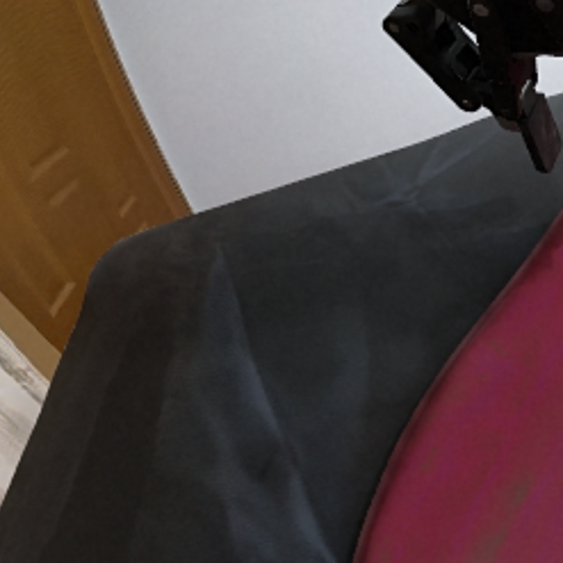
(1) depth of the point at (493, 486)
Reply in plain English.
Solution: I'd estimate 0.109 meters.
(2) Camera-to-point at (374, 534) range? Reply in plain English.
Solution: The point at (374, 534) sits about 0.116 meters away.
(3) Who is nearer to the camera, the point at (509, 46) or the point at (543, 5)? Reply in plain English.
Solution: That's the point at (543, 5).
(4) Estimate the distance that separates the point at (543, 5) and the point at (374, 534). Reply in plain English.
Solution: Roughly 0.167 meters.
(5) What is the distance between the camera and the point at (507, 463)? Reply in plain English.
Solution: I'd estimate 0.112 meters.
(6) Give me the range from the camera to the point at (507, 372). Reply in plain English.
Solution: 0.134 meters, roughly.
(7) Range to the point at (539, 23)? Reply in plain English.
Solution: The camera is 0.108 meters from the point at (539, 23).
